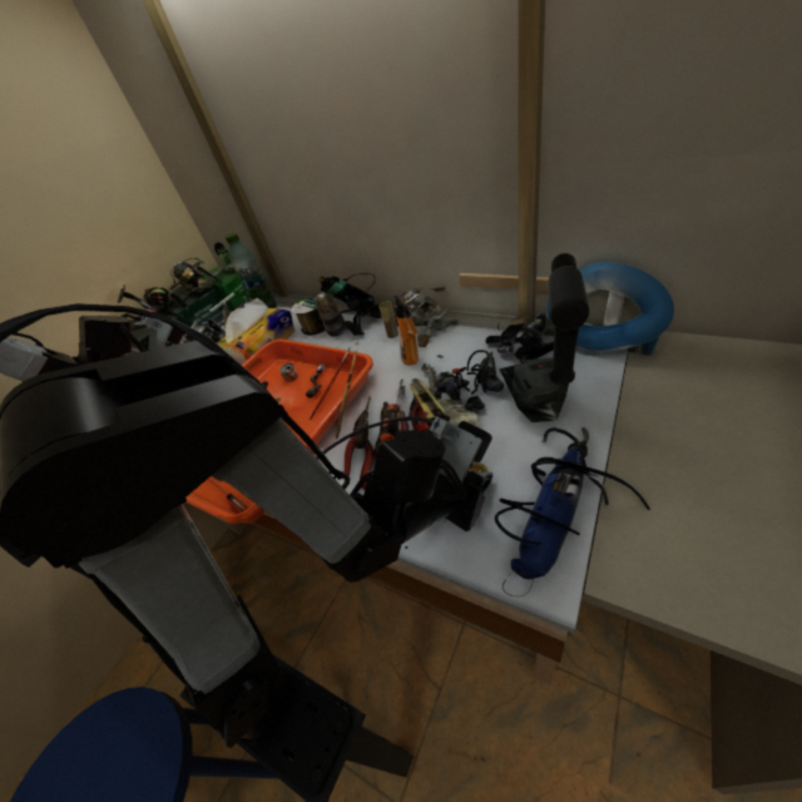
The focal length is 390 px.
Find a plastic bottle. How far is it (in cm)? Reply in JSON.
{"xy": [258, 283], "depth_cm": 106.6}
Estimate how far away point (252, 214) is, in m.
1.04
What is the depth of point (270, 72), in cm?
76.9
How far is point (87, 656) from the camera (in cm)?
113.8
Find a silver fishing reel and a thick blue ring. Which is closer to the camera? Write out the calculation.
Silver fishing reel: at (419, 305), depth: about 85.5 cm
Thick blue ring: at (618, 285), depth: about 69.6 cm
Depths: 69.6 < 85.5
Closer: thick blue ring
